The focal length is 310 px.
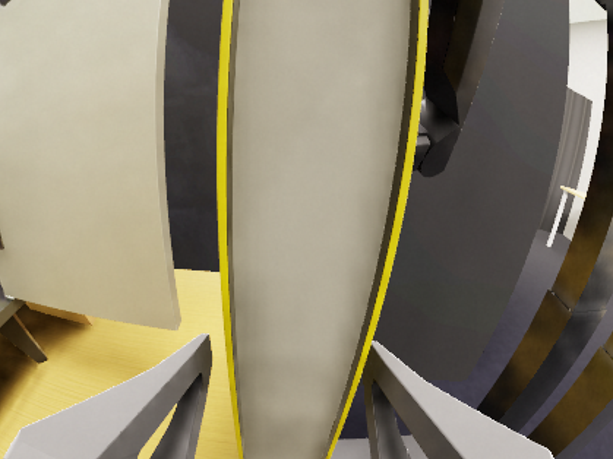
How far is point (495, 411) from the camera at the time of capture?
29.9 cm

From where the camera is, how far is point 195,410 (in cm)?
8.4

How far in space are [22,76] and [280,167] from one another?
0.280m

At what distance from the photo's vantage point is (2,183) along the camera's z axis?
0.640 feet

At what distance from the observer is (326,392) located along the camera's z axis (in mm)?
93

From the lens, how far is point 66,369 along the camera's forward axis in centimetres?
31.1

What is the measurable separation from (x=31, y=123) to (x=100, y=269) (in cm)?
14.8

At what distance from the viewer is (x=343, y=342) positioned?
8.4 centimetres

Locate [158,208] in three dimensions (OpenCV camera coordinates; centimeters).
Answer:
(-11.1, -1.7, 21.4)

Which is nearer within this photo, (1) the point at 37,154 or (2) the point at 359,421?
(1) the point at 37,154

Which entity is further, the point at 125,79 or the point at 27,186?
the point at 27,186

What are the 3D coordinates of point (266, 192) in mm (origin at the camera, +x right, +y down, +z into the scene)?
(-8, -8, 66)

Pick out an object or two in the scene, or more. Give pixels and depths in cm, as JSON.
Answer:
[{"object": "yellow book", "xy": [290, 63], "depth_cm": 5.6}]

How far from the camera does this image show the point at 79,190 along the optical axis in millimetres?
205

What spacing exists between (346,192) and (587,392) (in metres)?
0.312

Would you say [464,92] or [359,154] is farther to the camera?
[464,92]

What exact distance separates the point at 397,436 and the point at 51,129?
298mm

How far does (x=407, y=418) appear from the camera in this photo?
6.5 cm
